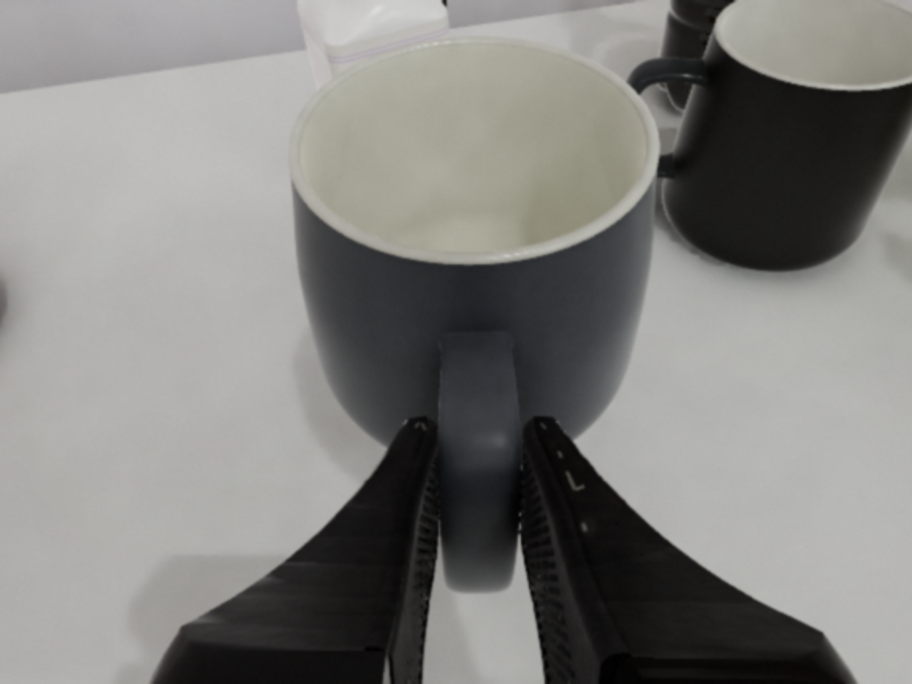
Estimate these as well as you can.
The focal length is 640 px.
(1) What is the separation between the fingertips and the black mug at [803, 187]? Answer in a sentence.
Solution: Measured at the fingertips, my distance to the black mug at [803, 187] is 20.5 centimetres.
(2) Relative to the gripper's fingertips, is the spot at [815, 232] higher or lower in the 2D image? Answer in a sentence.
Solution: The spot at [815, 232] is higher in the 2D image.
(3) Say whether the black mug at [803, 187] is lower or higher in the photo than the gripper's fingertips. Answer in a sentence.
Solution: The black mug at [803, 187] is higher in the photo.
